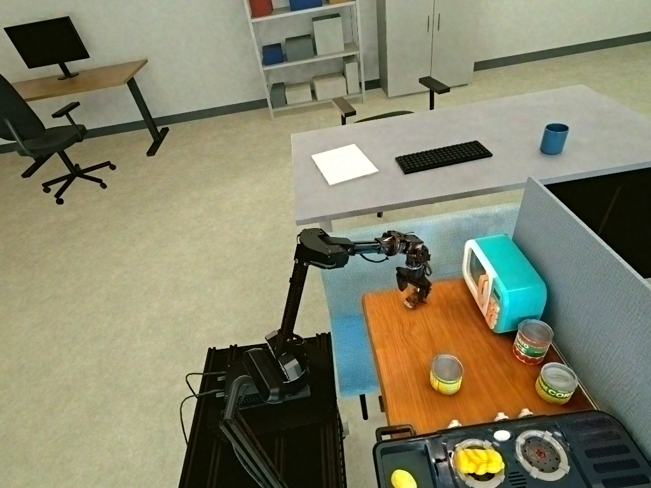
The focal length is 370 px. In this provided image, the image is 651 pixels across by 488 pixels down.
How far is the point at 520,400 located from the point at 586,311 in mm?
230

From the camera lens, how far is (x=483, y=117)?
1731mm

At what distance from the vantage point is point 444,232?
108.6cm

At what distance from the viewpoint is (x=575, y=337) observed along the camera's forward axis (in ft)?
2.574

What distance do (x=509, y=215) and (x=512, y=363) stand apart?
441 mm

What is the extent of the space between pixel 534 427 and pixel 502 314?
0.230 m

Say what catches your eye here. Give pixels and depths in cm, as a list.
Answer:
- black computer keyboard [406,162]: 147.5 cm
- desk mug [554,133]: 135.2 cm
- yellow-orange lumpy toy [471,462]: 64.1 cm
- turquoise toy microwave [487,272]: 86.9 cm

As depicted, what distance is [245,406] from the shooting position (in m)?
0.822

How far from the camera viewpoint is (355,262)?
1.118 metres

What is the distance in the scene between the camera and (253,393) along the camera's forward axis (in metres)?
0.801

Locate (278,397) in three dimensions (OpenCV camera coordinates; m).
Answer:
(-0.061, 0.202, 0.480)

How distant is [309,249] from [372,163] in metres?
0.981

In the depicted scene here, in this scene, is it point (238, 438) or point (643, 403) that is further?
point (643, 403)

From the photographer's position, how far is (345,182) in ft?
4.819

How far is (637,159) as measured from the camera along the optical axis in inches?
51.59

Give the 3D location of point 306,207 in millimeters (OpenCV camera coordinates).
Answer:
(-70, -137, 1372)

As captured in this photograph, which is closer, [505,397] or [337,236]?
[505,397]

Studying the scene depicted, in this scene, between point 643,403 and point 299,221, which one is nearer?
point 643,403
